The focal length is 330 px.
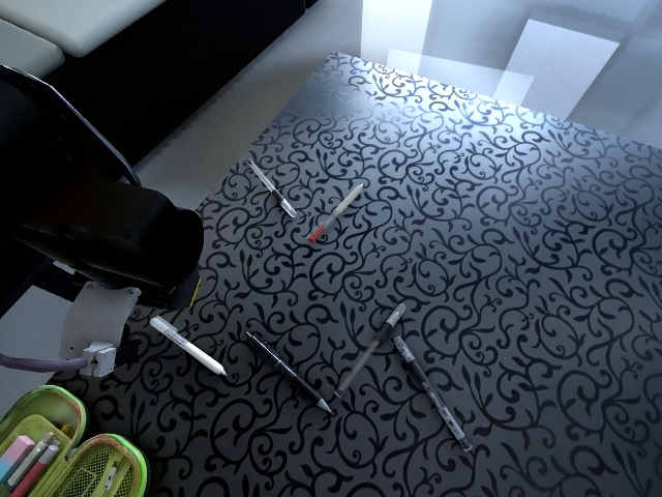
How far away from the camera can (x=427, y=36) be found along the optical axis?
1.48m

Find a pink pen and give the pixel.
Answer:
(46, 456)

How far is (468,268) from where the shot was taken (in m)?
0.50

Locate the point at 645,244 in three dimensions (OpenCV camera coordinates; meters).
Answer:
(0.479, -0.006, 0.508)

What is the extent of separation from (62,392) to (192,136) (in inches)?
41.04

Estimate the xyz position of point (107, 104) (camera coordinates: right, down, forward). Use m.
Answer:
(-0.647, -0.417, 0.964)

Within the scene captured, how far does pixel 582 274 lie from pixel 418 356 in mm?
277

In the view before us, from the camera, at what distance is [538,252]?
0.51 meters

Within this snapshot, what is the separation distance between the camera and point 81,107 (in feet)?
2.99

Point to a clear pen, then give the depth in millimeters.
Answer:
(289, 209), 549 millimeters

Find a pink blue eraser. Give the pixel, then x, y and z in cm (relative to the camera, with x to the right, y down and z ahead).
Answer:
(12, 452), at (-37.0, 23.8, 38.9)

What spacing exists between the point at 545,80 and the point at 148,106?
1469 millimetres

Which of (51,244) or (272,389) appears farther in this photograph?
(272,389)

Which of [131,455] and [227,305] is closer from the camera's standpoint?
[131,455]

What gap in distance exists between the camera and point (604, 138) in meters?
0.61

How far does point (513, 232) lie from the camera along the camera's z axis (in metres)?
0.53

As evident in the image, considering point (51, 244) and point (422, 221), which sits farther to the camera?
point (422, 221)

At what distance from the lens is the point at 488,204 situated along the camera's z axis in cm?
55.2

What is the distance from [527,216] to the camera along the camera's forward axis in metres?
0.54

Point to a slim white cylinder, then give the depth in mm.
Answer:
(174,337), 459 mm

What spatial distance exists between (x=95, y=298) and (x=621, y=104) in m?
1.70
